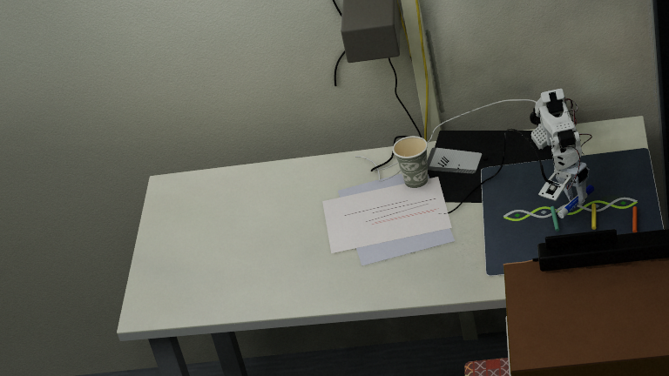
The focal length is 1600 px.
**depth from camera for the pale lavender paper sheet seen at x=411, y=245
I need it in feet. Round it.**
12 feet.

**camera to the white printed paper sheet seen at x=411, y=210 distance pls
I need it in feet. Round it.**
12 feet.

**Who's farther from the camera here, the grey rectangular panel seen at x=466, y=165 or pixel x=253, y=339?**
Pixel x=253, y=339.

